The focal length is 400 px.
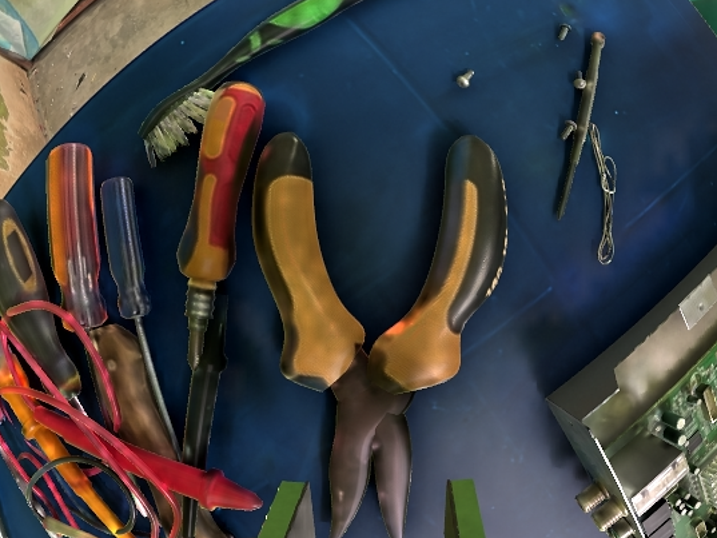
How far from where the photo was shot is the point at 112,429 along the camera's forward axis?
143mm

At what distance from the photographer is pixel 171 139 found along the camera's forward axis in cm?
14.5

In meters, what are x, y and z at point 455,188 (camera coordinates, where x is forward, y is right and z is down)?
(0.136, 0.034, -0.028)

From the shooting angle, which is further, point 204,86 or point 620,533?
point 204,86

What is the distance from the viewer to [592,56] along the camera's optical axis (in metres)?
0.144

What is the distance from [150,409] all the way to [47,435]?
7.3 cm

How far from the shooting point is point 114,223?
144 mm

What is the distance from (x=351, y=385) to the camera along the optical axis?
0.138 metres

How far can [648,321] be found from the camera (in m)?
0.134

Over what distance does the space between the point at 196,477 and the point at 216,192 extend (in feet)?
0.343

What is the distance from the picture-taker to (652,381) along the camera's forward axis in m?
0.138

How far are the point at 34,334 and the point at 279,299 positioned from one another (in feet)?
0.398

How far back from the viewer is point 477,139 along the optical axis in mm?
138

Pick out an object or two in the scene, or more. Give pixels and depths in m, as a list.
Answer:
- large orange screwdriver [79,281]: 0.141 m

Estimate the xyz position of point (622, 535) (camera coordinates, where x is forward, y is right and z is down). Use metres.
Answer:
(0.108, 0.103, 0.104)

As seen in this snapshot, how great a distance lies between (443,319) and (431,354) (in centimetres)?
1.3
